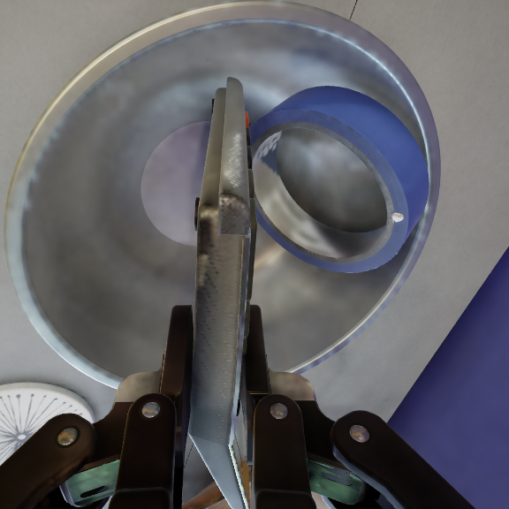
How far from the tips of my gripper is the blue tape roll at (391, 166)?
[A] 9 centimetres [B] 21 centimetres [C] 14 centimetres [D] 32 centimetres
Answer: A
